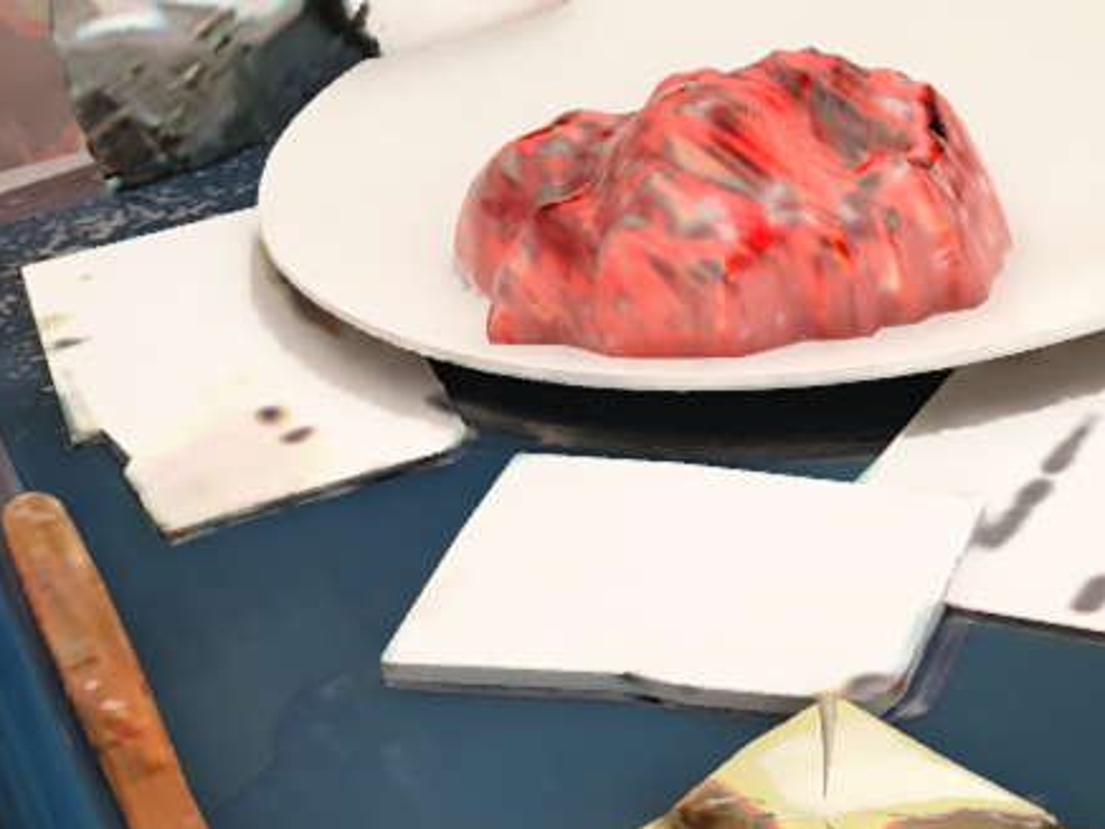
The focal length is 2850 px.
How wide is the red meat at (855, 163), so I know how far to open the claw? (in mm)
About 110 millimeters
At what distance from the camera does the red meat at (855, 163) appear? (in mm)
About 572 millimeters
What's the range from the camera to the flat white sheet at (312, 394)? (in mm)
About 599 millimeters
